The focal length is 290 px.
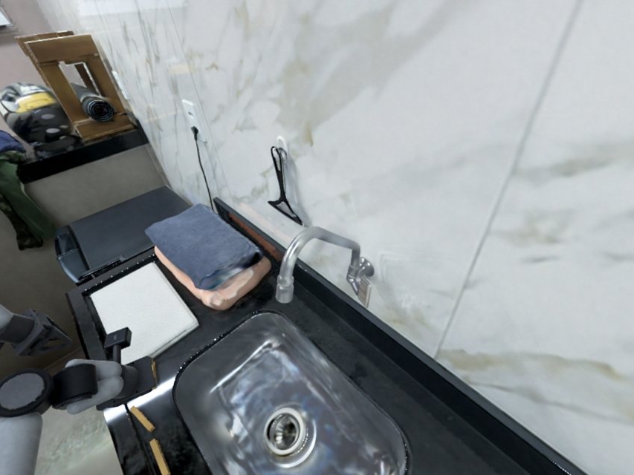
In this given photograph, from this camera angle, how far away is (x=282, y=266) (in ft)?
1.21

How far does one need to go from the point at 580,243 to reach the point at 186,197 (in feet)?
5.40

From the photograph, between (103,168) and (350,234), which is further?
(103,168)

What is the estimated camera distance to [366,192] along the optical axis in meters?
0.50

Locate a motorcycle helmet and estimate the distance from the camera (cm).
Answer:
(45, 118), 131.9 cm

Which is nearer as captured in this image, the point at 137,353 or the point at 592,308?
the point at 592,308

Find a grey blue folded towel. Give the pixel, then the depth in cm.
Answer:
(192,251), 85.4 cm

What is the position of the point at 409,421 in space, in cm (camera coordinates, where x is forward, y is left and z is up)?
(61.1, -20.0, -39.6)

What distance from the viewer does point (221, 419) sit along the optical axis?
79.0cm

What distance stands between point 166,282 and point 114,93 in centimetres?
111.7

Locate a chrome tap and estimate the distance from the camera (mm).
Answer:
[319, 233], 397 mm

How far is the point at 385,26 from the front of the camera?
334 mm

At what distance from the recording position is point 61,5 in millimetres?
1474

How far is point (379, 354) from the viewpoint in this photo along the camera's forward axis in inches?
28.60

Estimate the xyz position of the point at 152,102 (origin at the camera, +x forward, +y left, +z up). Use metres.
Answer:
(1.159, 0.652, 0.540)

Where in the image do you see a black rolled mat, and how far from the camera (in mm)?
(102, 110), 1412 mm

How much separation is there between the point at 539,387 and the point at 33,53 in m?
1.94

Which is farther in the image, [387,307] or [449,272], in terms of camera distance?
[387,307]

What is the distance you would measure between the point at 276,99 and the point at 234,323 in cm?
60.6

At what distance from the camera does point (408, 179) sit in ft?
1.38

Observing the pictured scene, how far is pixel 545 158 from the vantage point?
281 millimetres
